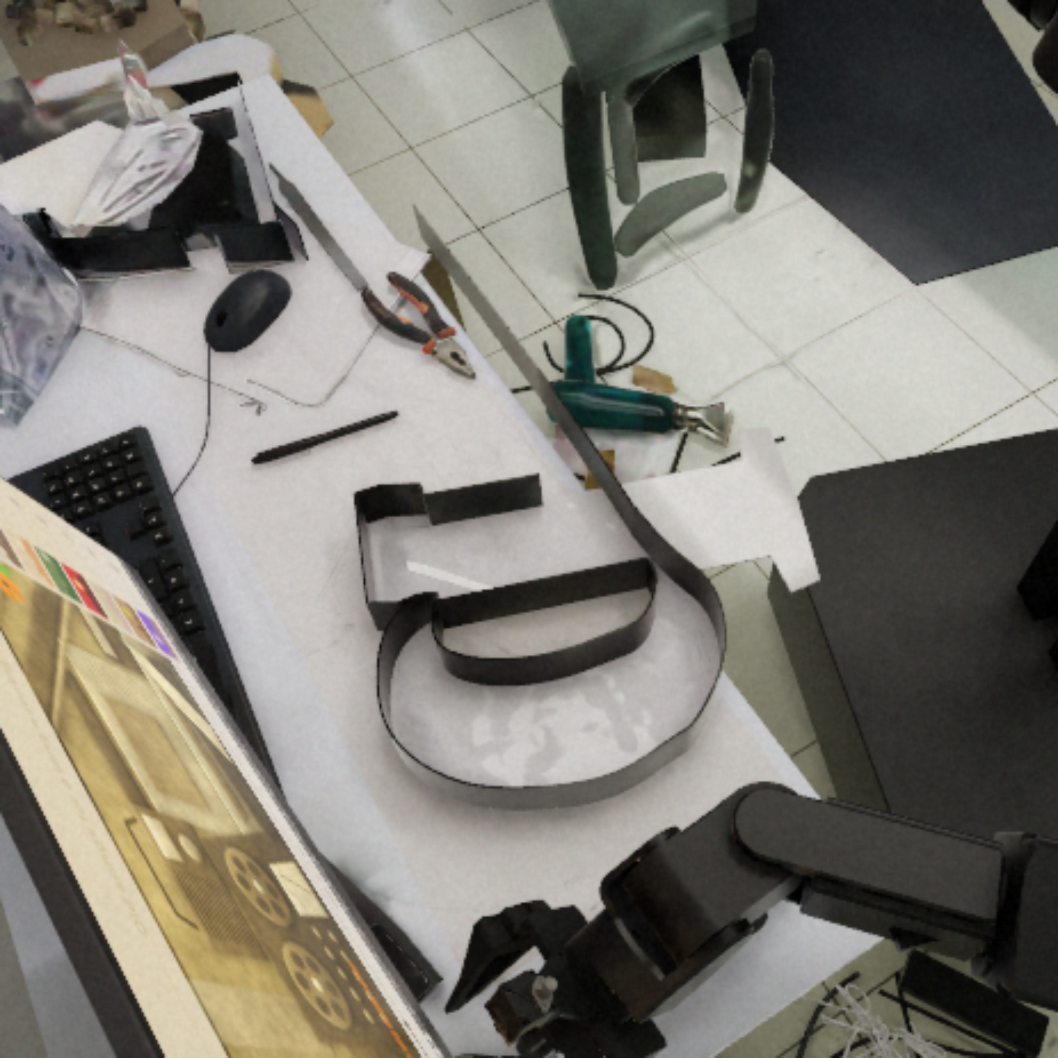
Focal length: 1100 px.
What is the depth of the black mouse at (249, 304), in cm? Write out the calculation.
Real span ≈ 10.3 cm
Edges: (210, 345), (280, 274)
Span in the image = sqrt((280 - 210)^2 + (345 - 274)^2) = 100 px
Depth = focal length * real span / span in the image = 1100 * 10.3 / 100 = 113.3 cm
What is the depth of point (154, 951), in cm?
42.7
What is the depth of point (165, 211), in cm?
117.5
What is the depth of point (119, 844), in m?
0.472
